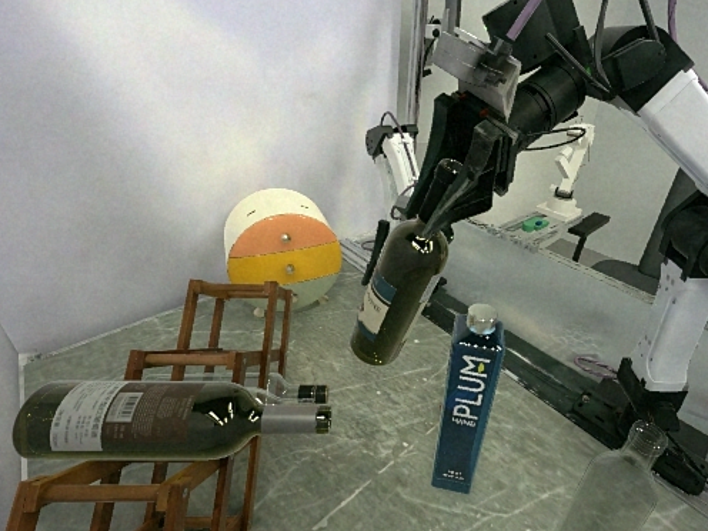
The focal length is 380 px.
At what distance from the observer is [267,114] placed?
938 mm

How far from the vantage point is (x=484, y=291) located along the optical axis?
0.97 meters

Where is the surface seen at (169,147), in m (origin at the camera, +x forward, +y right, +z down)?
(0.851, -0.379, -0.253)

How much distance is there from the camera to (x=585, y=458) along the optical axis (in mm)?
575

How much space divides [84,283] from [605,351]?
1.13 meters

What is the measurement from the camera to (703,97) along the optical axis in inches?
12.09

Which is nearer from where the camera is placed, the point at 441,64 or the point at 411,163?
the point at 441,64

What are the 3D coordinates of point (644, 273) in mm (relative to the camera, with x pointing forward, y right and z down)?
(1487, 1282, 34)

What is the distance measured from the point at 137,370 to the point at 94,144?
1.676 feet

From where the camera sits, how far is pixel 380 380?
29.02 inches

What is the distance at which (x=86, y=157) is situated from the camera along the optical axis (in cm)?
78.1

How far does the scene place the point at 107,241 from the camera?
0.86m

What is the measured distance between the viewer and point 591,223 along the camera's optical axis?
1.45 metres

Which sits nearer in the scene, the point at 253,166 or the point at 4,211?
the point at 4,211

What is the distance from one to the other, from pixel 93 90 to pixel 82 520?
688 millimetres

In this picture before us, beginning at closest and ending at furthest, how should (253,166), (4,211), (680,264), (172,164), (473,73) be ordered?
(473,73) < (680,264) < (4,211) < (172,164) < (253,166)

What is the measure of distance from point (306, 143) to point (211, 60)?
0.28 meters

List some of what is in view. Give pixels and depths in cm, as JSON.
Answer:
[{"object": "clear empty glass bottle", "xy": [605, 503], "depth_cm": 36.4}, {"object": "brown wooden wine rack", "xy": [156, 494], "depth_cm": 35.1}, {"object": "blue square bottle", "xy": [466, 401], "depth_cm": 45.0}, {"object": "dark green wine bottle", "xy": [94, 427], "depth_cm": 39.6}, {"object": "round container", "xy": [260, 226], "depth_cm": 78.2}]
